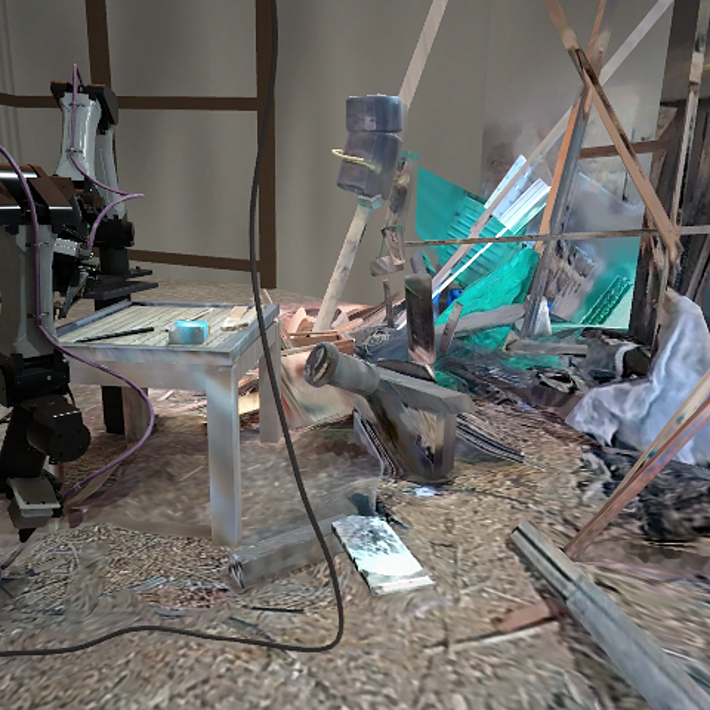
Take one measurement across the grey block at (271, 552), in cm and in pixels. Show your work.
Real size ≈ 6.2 cm
Edges: (266, 538), (280, 575)
Size in pixels = √((280 − 266)² + (575 − 538)²) = 40 px
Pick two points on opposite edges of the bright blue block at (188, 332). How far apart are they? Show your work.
Real size ≈ 6.8 cm
Edges: (168, 332), (209, 332)
Size in pixels = 209 − 168 = 41 px
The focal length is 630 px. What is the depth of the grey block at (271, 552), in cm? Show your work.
Distance = focal length × real size ÷ size in pixels = 630 × 6.2 ÷ 40 = 97.7 cm
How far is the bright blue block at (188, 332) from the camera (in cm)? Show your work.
Distance = focal length × real size ÷ size in pixels = 630 × 6.8 ÷ 41 = 104.5 cm
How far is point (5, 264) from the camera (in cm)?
80.9
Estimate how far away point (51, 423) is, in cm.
83.6
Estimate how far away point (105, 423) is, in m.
1.528
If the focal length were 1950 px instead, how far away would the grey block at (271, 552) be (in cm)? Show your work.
Distance = focal length × real size ÷ size in pixels = 1950 × 6.2 ÷ 40 = 302.2 cm
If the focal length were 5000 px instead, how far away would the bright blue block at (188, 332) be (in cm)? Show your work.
Distance = focal length × real size ÷ size in pixels = 5000 × 6.8 ÷ 41 = 829.3 cm
